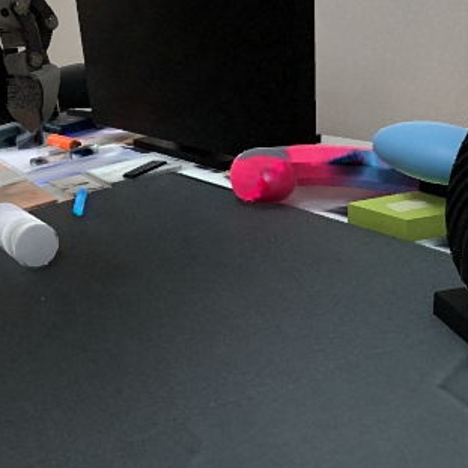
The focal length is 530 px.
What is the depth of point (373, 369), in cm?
22.3
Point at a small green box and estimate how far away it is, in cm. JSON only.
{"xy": [407, 208], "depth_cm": 35.5}
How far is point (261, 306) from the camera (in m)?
0.28
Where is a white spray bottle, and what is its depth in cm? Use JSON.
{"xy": [2, 227], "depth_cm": 35.8}
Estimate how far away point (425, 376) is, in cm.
21.6
